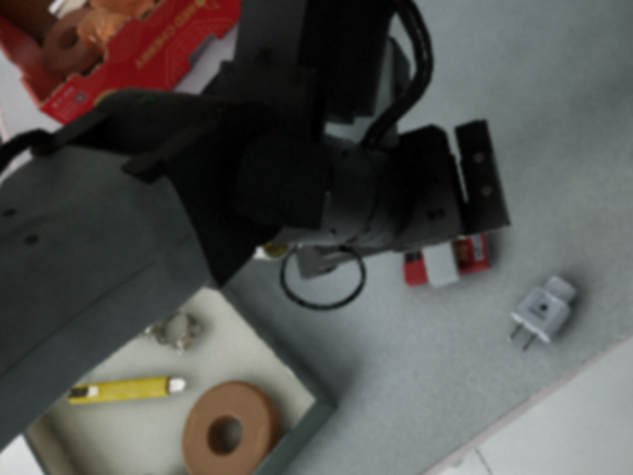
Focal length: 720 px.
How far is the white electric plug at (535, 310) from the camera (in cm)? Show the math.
Real span ~ 3.2 cm
Opposite edges: (522, 301), (559, 326)
Apparent span = sqrt((559 - 522)**2 + (326 - 301)**2) = 45 px
Distance from the camera = focal length * real span / apparent span = 720 * 3.2 / 45 = 51.2 cm
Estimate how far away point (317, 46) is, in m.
0.315
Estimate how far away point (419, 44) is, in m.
0.342
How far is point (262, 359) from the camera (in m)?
0.609
